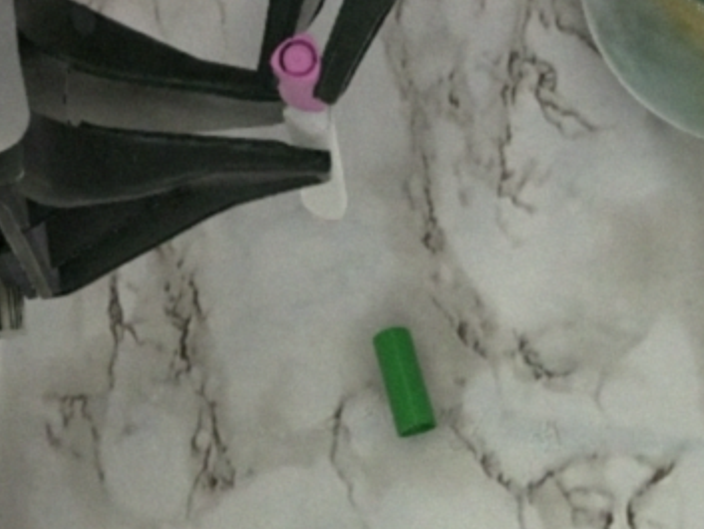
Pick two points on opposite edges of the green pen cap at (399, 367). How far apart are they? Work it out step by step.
Physical span ≈ 3.2 cm
Endpoints: (388, 327), (418, 433)
Apparent span = √((418 - 388)² + (433 - 327)²) = 110 px
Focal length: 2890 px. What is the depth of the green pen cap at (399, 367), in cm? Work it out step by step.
Depth = focal length · physical span / apparent span = 2890 · 3.2 / 110 = 84.1 cm
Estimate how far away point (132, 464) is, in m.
0.848
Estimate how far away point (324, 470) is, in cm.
84.8
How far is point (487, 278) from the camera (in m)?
0.867
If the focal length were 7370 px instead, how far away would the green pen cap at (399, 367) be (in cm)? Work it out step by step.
Depth = focal length · physical span / apparent span = 7370 · 3.2 / 110 = 214.4 cm
